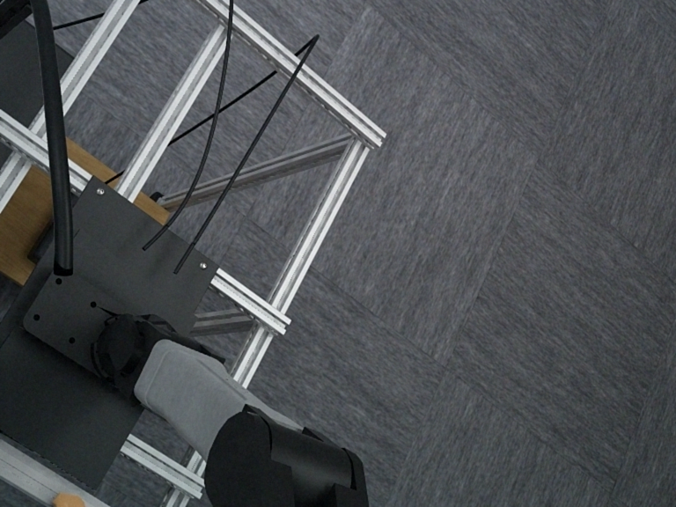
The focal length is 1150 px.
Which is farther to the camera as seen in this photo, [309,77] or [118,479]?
[118,479]

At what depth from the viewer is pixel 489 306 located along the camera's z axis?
2.244 m

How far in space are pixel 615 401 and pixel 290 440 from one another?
5.812 ft

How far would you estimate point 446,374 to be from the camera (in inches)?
85.29

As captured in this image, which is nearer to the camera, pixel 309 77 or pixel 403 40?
pixel 309 77

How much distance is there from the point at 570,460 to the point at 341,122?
1242 mm

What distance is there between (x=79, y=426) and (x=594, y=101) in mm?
1670

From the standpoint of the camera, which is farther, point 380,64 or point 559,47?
point 559,47

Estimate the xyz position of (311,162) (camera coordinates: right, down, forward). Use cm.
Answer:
(-3.4, -11.5, 144.6)

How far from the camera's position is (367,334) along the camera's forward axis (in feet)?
6.808

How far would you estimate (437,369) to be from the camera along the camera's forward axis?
215.6 centimetres

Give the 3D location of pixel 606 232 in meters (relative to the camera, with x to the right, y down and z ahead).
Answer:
(0.573, -0.044, 2.448)

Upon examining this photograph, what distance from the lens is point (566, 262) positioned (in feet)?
7.783

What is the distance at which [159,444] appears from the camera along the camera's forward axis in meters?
1.829

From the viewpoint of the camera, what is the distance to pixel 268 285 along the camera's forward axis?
197.2 centimetres

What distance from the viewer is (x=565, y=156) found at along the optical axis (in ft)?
7.887

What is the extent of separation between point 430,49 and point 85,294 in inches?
50.94

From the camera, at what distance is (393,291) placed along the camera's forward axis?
6.950 ft

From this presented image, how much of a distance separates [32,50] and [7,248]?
34.3 centimetres

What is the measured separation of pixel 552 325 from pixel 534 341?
6.0 cm

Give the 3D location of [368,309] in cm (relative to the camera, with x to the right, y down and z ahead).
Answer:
(5.5, 10.1, 208.2)

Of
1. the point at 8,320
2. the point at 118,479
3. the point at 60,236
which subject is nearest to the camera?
the point at 60,236

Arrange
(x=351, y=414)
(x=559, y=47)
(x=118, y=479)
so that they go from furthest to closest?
(x=559, y=47) > (x=351, y=414) > (x=118, y=479)
